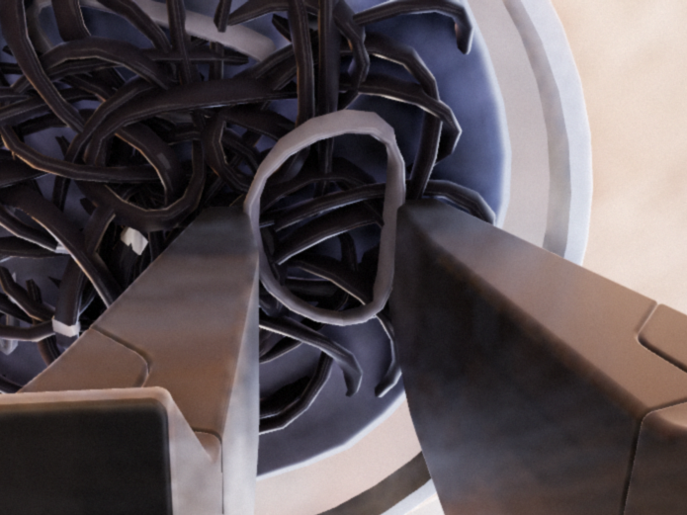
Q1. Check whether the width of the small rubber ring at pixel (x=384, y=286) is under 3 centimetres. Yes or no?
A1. yes

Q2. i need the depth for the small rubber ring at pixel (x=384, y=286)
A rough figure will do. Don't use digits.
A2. eleven centimetres

